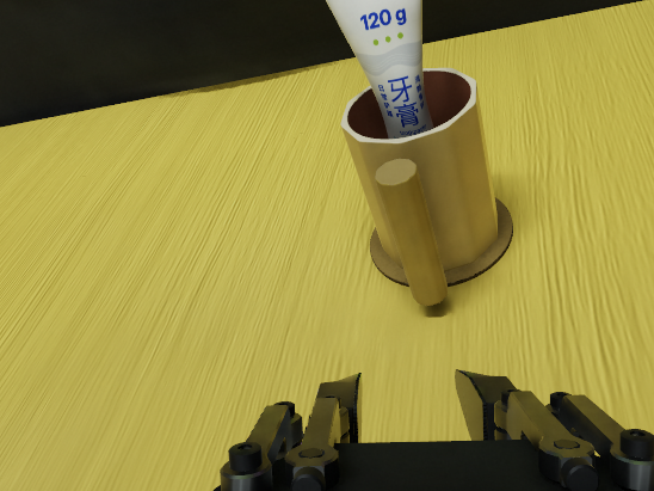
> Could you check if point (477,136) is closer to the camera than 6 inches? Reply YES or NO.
NO
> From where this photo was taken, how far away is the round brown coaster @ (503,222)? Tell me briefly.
Roughly 15.3 inches.
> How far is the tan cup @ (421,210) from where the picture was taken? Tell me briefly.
Roughly 11.8 inches from the viewpoint.
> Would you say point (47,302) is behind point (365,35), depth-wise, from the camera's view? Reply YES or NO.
YES
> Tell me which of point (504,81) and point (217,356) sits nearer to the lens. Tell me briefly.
Point (217,356) is nearer the lens.
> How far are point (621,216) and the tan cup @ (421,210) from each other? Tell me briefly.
Straight line: 6.1 inches.
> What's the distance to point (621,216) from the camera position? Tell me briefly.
It's roughly 14.3 inches from the lens.
